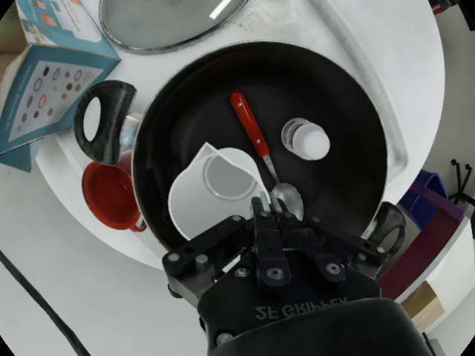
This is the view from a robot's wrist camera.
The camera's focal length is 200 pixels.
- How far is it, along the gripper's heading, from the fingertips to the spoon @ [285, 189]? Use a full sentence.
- Along the tool axis, the spoon @ [285, 189] sits beyond the tool tip by 9.0 cm.
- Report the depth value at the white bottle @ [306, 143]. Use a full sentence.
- Seen from the camera, the white bottle @ [306, 143] lies at a depth of 17.6 cm.
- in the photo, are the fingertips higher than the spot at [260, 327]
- Yes.
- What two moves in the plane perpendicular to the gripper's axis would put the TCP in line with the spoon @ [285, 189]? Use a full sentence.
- To center the spoon @ [285, 189] on the tool axis, the gripper moves 4.6 cm to the right and 2.9 cm down.
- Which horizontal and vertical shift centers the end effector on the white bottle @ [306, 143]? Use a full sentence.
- To line the gripper up with the white bottle @ [306, 143], it should move 4.3 cm to the right and 4.8 cm up.
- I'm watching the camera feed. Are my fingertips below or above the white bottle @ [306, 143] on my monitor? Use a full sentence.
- In the camera image, the fingertips are below the white bottle @ [306, 143].
